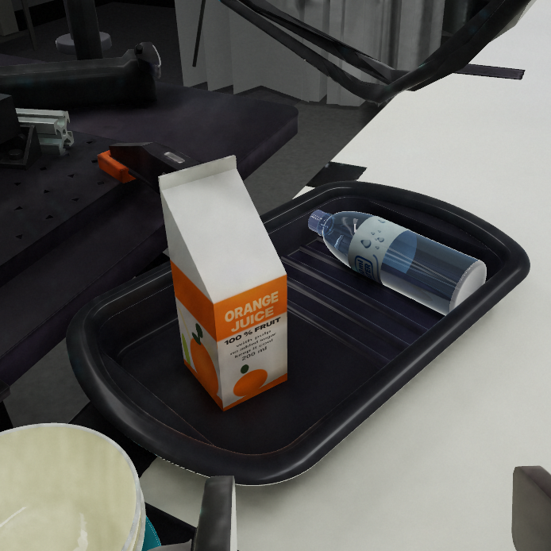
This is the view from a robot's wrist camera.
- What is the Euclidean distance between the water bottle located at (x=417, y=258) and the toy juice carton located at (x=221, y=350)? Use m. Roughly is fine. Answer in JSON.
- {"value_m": 0.13}
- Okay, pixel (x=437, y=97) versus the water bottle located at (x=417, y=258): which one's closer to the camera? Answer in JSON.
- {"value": "water bottle located at (x=417, y=258)"}
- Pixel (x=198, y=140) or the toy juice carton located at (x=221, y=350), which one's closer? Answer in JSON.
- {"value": "toy juice carton located at (x=221, y=350)"}
